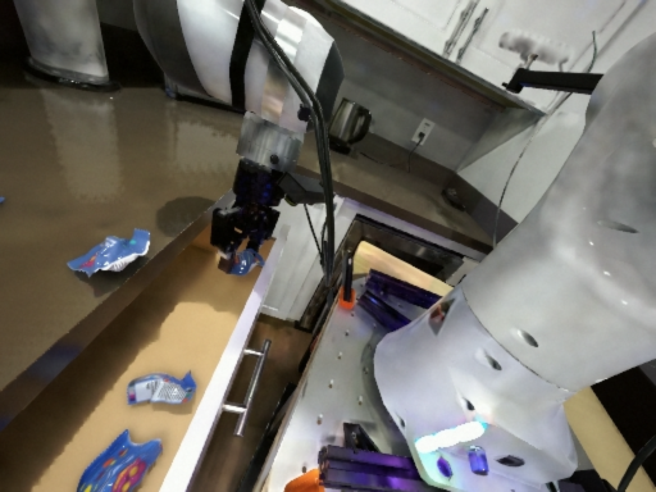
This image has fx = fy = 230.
For the surface at 600,196 and the blue sachet seen at 101,474, which is farther from the camera? -> blue sachet seen at 101,474
Checking: how far is the silver electric kettle seen at 347,130 from my camera right now? In cm, please. Leave out the unit. -> 97.1
Could you estimate how far the surface at 550,442 is from the camera? In cm, please. Leave out the unit. -> 19.0
Next: depth of the surface at 139,142 minus depth of the surface at 538,450. In cm, please. Leave out the unit. -> 27.2
Check which of the surface at 121,283 and the surface at 445,41 is farther from the camera. -> surface at 445,41
For this image, determine the depth of the surface at 28,464. In cm, please. Leave out the unit. -> 23.3
Length of the straight line joining the blue sachet seen at 101,474 and the surface at 139,142? In cm, please. Leave out the unit. -> 52.5
